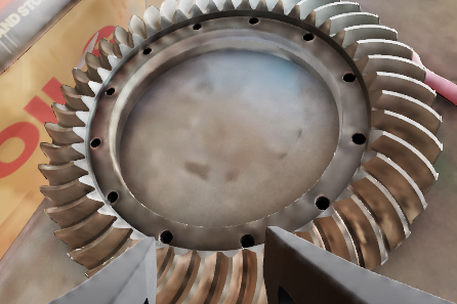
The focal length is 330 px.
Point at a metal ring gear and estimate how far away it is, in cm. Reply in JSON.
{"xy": [386, 141], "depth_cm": 19.3}
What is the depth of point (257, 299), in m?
0.167
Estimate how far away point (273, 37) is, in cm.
27.6
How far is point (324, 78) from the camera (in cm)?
25.3
